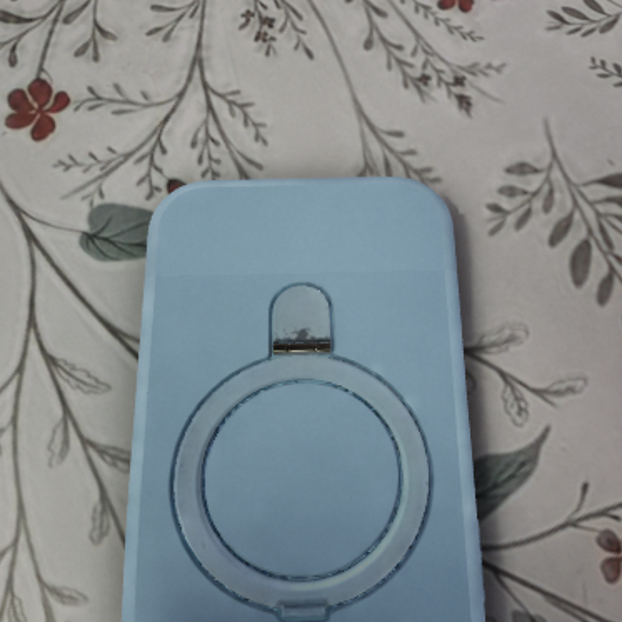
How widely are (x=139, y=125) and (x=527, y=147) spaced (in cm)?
10.9

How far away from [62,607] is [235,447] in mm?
54

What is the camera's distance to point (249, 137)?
0.571ft

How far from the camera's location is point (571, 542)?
128mm

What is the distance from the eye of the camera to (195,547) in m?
0.120

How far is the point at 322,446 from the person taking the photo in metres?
0.127

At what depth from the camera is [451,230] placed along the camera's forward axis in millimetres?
146

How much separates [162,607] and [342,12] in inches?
6.69

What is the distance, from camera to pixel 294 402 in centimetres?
13.1

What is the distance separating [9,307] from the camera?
0.160 m

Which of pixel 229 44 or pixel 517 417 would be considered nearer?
pixel 517 417

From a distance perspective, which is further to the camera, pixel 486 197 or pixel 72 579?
pixel 486 197

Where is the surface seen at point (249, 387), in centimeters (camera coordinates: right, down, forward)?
(-1.4, 1.8, 13.3)

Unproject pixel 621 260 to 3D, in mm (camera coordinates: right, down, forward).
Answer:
(83, -13, 153)

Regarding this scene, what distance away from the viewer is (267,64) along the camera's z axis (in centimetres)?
18.3
